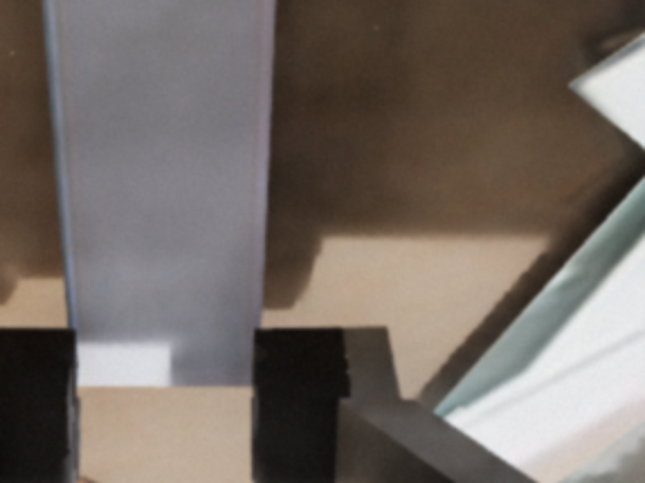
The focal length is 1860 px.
does the spot at [365, 284] sit closer to the lens than the grey strip at [156, 237] does No.
Is the distance from the camera to the spot at [30, 324] greater than the distance to the spot at [158, 162]? Yes.
From where this photo was taken, how far away is the spot at [340, 156] (centimeters)? Roughly is fine. Maybe 20 cm.
